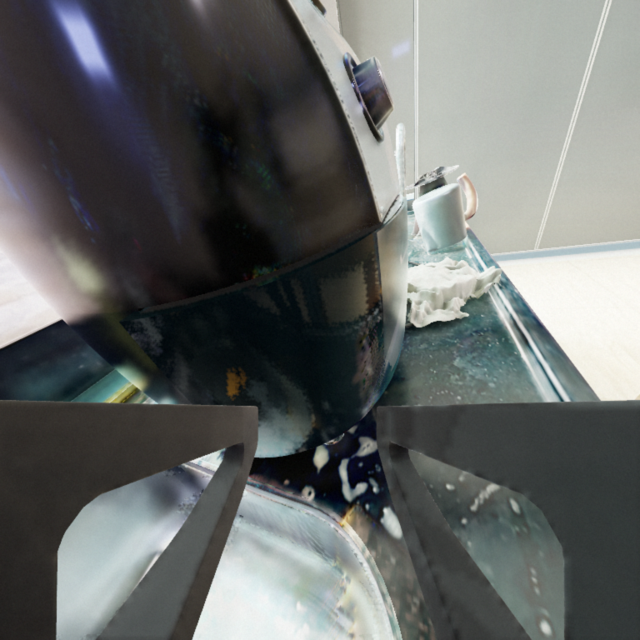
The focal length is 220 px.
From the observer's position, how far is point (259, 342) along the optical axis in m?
0.092

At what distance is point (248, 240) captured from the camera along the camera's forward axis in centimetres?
8.0

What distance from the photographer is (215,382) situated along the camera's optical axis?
0.331 feet

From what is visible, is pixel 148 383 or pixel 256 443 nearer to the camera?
pixel 256 443

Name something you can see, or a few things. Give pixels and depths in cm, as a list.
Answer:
- mug (444, 220): 42.9 cm

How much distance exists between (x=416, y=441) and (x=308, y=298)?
61mm

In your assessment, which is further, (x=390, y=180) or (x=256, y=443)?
(x=390, y=180)

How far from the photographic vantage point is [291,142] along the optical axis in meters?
0.076

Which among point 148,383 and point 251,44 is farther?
point 148,383

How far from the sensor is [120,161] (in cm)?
6.5

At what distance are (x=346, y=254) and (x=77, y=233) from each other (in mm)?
98

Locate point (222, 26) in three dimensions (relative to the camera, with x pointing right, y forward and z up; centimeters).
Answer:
(-2.7, 6.1, 8.1)

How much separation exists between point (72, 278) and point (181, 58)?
3.55 inches

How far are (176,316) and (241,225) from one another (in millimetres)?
41

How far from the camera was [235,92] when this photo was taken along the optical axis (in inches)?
2.57

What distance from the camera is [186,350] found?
9.0cm

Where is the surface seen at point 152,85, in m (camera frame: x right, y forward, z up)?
(-0.045, 0.059, 0.064)

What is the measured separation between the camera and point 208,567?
0.153 feet
